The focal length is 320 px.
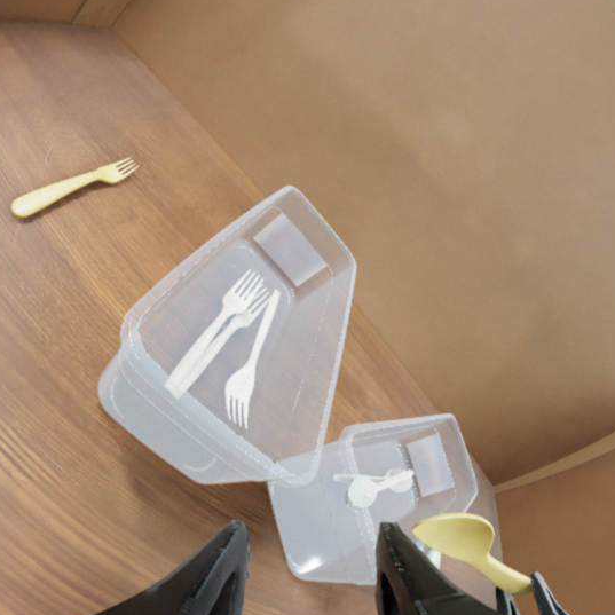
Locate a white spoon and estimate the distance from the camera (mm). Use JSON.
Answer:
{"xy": [372, 489], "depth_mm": 323}

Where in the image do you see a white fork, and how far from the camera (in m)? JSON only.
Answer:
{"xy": [239, 380], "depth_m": 0.280}

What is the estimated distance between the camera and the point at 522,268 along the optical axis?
19.34 inches

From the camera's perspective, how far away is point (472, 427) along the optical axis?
0.70 m

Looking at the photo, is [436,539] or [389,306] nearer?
[436,539]

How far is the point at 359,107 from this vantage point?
1.406 feet

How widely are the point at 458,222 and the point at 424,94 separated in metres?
0.22

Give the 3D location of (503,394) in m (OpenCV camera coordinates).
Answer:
(0.455, 0.201, 0.635)

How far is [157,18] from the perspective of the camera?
0.38 meters

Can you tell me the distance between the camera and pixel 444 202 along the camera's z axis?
18.69 inches

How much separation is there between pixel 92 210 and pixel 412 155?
444 mm

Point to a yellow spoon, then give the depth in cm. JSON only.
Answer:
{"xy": [470, 530], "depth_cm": 11.1}

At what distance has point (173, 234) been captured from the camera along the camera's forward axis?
1.039 ft

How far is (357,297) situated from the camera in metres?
0.60

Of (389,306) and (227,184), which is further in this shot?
(389,306)

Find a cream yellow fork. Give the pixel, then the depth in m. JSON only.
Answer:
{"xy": [63, 188], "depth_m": 0.212}

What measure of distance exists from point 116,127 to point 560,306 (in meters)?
0.80

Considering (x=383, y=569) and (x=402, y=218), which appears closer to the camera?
(x=383, y=569)

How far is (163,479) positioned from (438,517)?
0.584 ft

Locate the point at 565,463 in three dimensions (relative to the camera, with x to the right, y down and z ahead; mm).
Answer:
(783, 472, 675)

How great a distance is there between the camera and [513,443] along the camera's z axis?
70.4 cm
